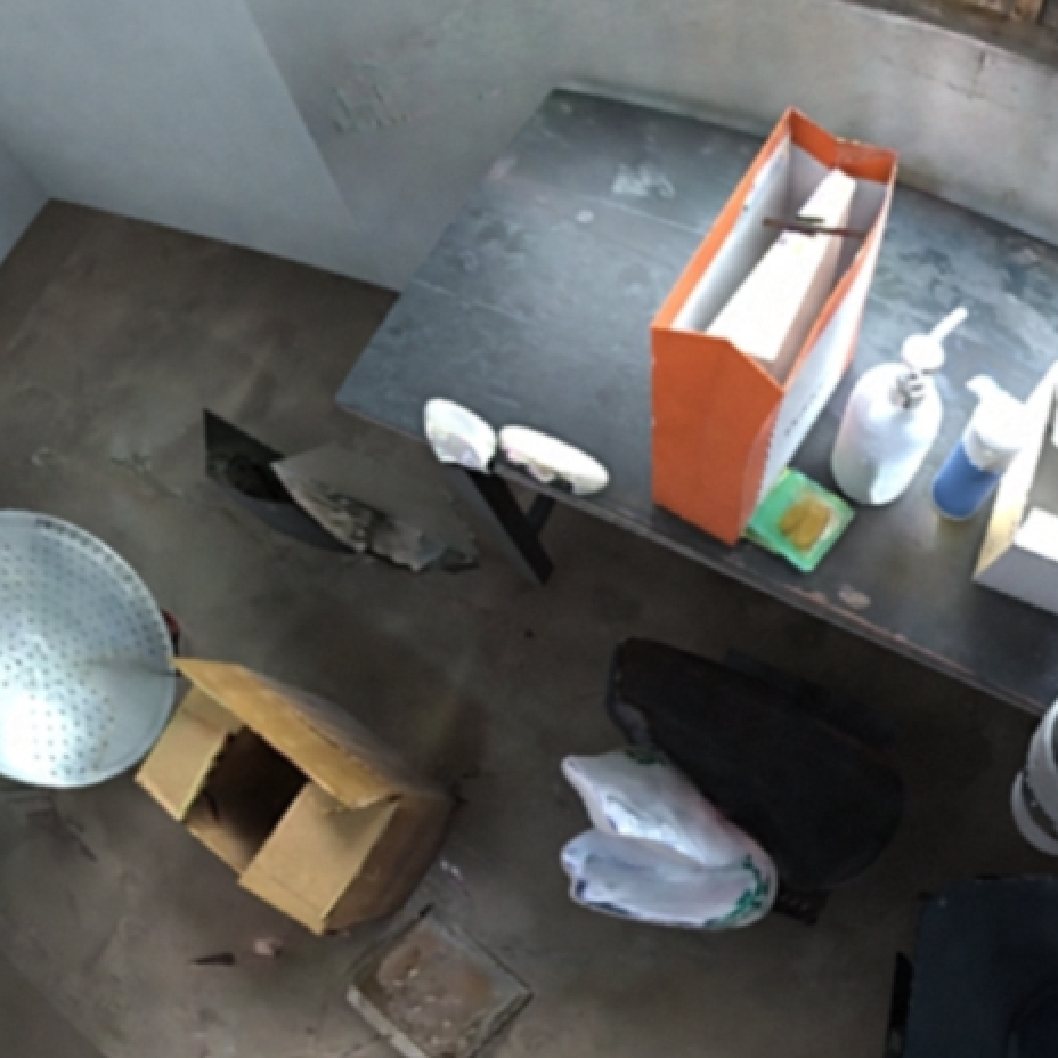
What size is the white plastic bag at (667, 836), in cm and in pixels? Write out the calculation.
Real size ≈ 23.9 cm
Endpoints: (574, 836), (750, 836)
Apparent size = 750 - 574 = 176 px
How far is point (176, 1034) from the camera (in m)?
1.360
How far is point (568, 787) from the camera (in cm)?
146.6
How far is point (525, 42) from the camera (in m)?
0.996
